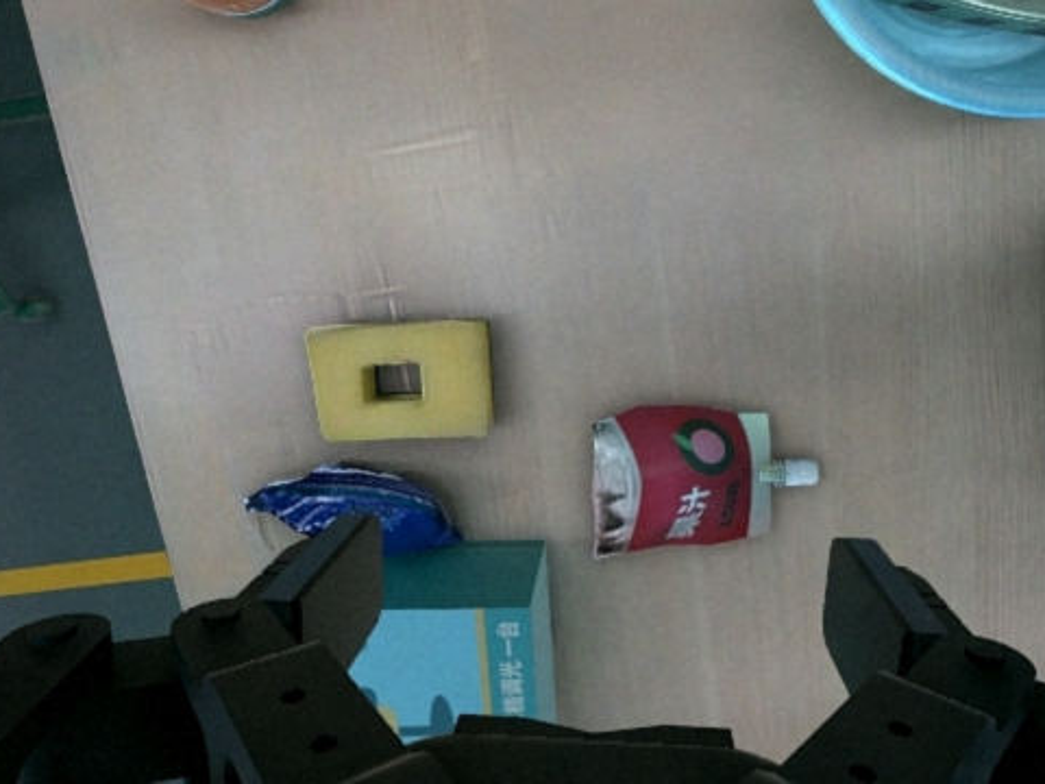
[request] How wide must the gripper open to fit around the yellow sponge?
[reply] About 66 mm.
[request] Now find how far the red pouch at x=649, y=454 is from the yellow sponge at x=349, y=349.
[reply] Around 180 mm, point to point.
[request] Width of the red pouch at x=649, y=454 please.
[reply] That'd be about 114 mm.
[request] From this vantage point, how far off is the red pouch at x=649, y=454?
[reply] I'd say 443 mm.
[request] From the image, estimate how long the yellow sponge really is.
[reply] Looks like 101 mm.
